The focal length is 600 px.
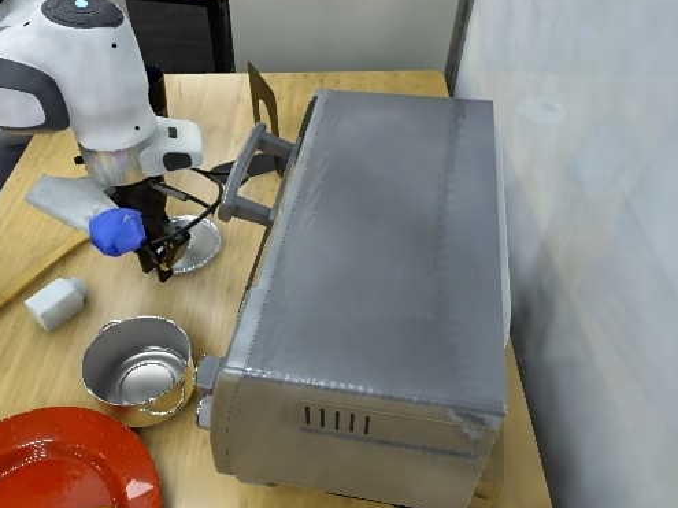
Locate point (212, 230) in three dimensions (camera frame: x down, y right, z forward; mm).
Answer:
(-34, -186, 875)

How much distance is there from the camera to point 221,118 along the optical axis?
109.2cm

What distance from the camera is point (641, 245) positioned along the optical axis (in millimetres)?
561

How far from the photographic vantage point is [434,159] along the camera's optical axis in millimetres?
584

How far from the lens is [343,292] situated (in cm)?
46.2

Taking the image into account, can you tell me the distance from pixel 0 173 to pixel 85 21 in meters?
1.465

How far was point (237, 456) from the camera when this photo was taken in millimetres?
503

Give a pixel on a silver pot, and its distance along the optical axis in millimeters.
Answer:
(148, 375), 693 millimeters

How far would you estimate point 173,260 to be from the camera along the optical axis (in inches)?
28.52

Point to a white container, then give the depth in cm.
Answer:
(69,301), 74.0 cm

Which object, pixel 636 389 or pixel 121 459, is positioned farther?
pixel 121 459

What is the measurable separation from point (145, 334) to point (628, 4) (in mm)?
613

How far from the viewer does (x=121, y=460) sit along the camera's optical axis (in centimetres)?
60.0

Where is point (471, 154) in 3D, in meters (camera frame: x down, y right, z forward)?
(-0.095, 0.125, 0.592)

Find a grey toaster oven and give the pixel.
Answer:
[356, 263]

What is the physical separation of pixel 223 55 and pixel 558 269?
1.490 meters

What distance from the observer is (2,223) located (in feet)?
2.899

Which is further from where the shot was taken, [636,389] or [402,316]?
[636,389]

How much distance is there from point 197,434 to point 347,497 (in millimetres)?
175

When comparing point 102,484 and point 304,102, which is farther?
point 304,102
